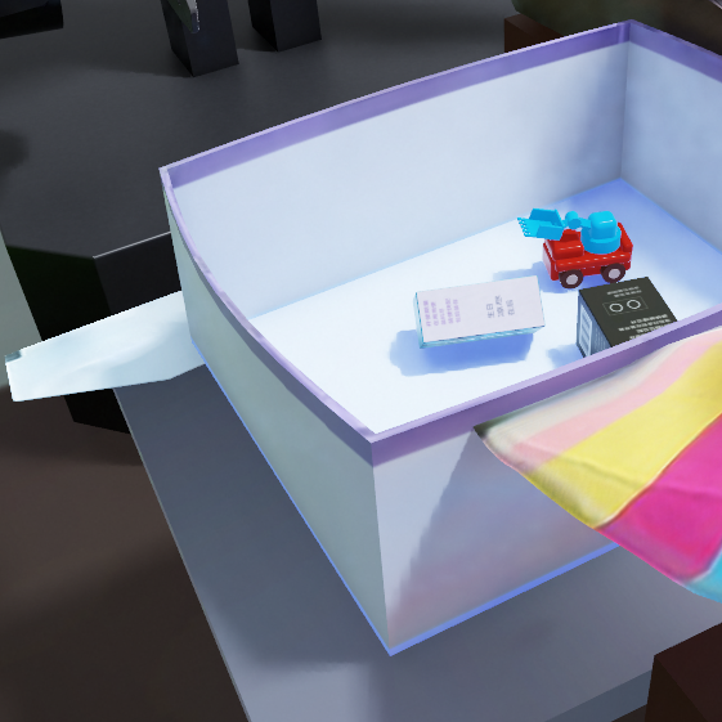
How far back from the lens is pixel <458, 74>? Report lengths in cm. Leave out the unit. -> 59.7
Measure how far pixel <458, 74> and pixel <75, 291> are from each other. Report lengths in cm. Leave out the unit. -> 41.1
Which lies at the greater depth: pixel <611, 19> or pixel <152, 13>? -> pixel <152, 13>
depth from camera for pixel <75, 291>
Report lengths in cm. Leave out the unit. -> 86.1
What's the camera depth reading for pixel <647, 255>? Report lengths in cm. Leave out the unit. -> 63.9
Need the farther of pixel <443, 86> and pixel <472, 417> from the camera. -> pixel <443, 86>
